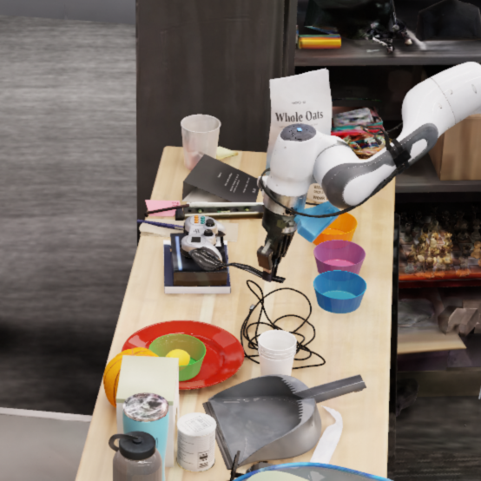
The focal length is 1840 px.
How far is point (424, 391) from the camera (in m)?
5.510
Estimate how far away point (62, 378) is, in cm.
555.3
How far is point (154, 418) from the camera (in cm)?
341.6
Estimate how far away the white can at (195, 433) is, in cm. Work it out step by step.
Real span ≈ 11.5 cm
Endpoints: (195, 472), (196, 412)
Span in the image = √((196 − 195)² + (472 − 412)²) = 60 px
Depth = focal length × real span ÷ span in the image = 1840 × 11.5 ÷ 60 = 352.7 cm
